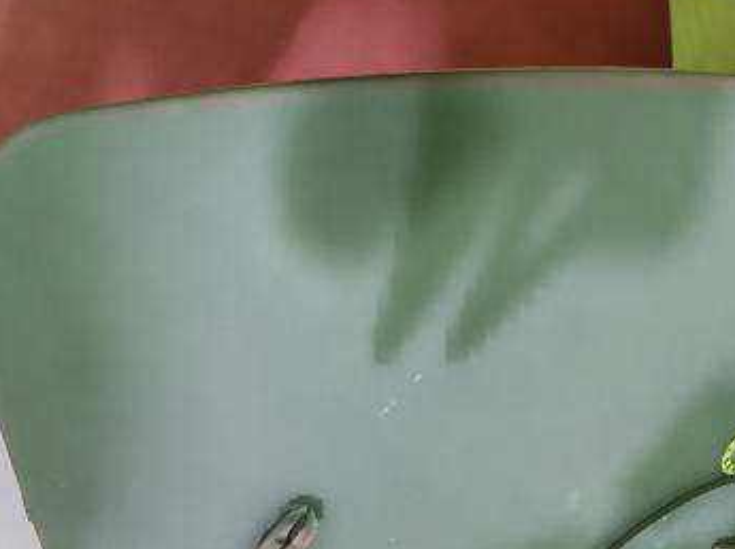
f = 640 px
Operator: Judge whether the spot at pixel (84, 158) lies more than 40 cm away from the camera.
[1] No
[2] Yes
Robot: [1]
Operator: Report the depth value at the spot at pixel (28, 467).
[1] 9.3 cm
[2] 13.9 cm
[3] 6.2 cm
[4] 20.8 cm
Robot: [4]
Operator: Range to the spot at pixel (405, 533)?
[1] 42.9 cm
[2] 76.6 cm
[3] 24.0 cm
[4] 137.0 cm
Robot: [3]
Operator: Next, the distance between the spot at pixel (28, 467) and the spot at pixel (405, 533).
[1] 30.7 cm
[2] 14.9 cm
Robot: [2]
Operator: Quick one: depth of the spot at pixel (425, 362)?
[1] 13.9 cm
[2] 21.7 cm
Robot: [2]
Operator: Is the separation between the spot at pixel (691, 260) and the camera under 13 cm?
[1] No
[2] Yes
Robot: [1]
